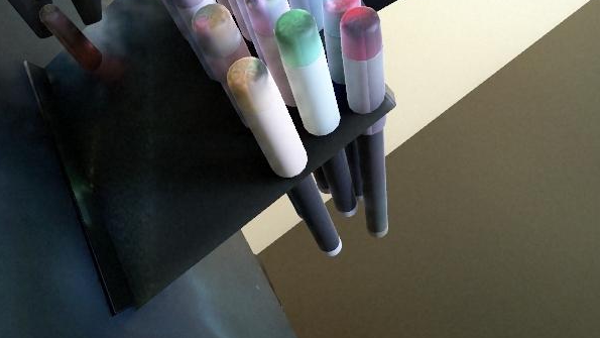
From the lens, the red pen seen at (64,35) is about 22.2 cm away.
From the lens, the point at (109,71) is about 24.1 cm away.
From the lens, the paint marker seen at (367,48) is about 15.4 cm away.
